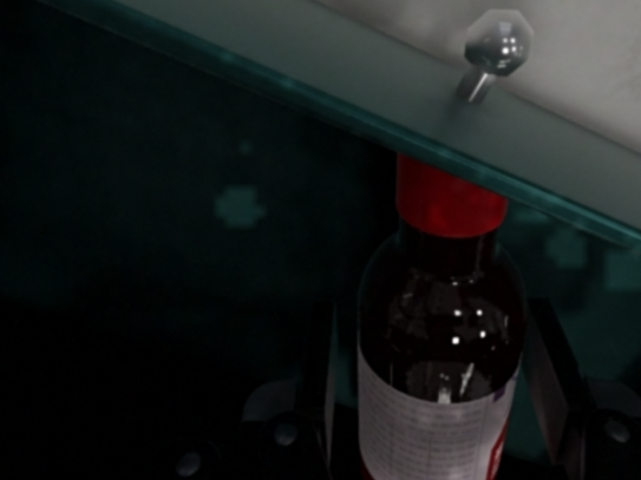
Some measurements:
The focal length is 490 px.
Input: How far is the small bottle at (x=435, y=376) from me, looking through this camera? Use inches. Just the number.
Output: 4.4
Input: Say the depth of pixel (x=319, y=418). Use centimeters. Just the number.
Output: 11.6
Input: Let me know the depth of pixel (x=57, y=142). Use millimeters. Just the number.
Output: 137
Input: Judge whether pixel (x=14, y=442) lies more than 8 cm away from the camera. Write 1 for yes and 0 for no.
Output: 1
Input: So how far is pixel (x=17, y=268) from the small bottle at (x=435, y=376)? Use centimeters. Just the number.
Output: 13.1
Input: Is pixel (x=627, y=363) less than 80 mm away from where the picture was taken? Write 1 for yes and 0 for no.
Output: 0
